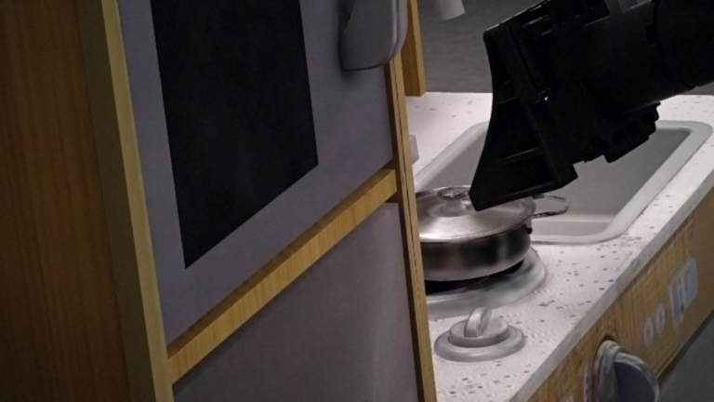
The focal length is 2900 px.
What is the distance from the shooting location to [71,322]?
1238mm

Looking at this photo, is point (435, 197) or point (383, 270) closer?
point (383, 270)

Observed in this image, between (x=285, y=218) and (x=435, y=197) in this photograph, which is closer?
(x=285, y=218)

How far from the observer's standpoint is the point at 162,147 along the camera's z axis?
1233 millimetres

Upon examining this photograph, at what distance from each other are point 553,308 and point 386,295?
1.008ft

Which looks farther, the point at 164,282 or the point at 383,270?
the point at 383,270

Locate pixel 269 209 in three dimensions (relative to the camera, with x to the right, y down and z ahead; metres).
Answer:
(-0.040, 0.004, 1.333)

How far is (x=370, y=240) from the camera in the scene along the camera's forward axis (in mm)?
1444

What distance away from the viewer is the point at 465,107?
218.7 centimetres

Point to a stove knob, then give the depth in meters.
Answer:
(480,335), 1.688 meters

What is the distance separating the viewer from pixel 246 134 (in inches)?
51.52

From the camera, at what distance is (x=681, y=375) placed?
6.329ft

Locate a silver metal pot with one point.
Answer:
(457, 253)

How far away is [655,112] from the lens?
5.667 ft

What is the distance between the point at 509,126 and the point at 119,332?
1.689 feet

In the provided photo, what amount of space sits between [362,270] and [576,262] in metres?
0.415

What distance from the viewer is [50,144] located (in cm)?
121.3

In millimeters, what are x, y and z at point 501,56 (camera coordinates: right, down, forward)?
(83, -83, 1665)

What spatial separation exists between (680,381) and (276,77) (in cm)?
66.4
